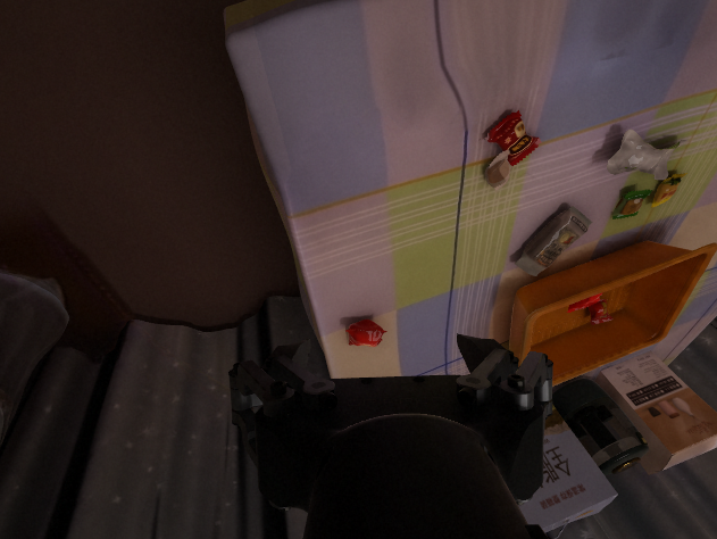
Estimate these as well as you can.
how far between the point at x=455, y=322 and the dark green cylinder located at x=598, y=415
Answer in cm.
43.3
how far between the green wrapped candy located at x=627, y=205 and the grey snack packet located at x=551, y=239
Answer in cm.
10.4
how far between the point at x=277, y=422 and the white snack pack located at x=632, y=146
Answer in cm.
39.8
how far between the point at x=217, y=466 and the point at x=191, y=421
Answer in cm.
15.9
